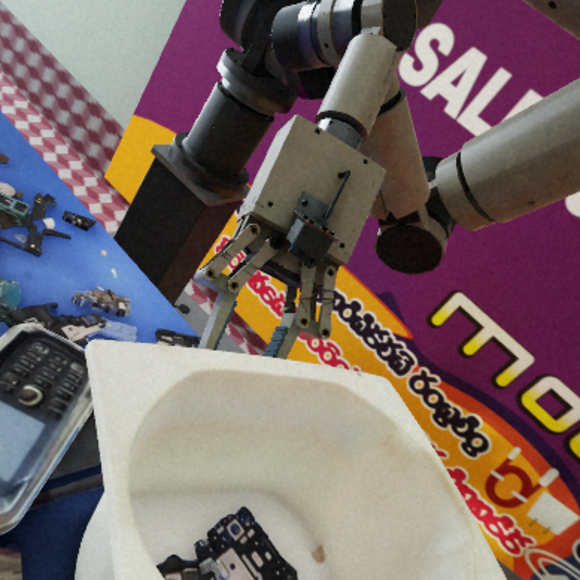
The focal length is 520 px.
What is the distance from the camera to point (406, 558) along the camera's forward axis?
0.298 meters

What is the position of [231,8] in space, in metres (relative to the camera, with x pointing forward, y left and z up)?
(0.693, 0.079, 0.378)

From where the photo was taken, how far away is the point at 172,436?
273 millimetres

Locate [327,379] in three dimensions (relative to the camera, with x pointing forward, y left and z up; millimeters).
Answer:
(303, -21, -52)

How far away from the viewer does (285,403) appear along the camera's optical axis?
0.979ft

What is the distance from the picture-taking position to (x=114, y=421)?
199 mm

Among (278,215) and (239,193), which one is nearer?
(278,215)

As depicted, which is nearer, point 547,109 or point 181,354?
point 181,354

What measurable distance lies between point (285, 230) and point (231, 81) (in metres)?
0.430

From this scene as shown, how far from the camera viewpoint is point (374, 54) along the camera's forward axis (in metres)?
0.400

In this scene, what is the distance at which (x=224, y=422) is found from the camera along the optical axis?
11.25 inches

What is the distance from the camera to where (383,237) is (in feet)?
1.981

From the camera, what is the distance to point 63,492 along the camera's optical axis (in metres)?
0.270

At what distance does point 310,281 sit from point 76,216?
0.217m

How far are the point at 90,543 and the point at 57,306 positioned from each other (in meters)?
0.184

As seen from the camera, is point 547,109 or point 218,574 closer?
point 218,574

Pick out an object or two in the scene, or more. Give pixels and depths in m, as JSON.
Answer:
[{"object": "white plastic tub", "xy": [357, 543], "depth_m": 0.325}]

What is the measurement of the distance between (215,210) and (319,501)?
1.867 feet
